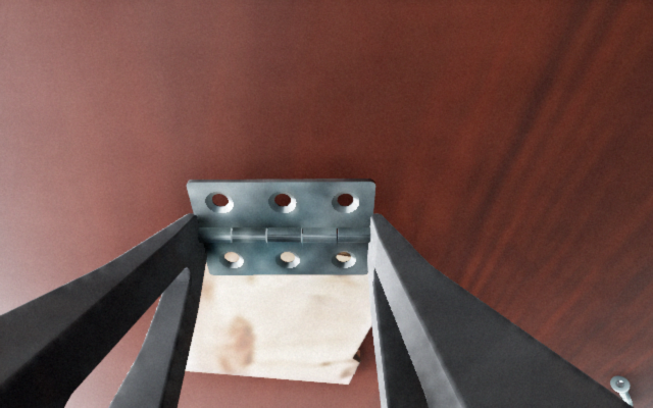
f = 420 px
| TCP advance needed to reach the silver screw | 2.0 cm |
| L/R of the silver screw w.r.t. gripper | right |
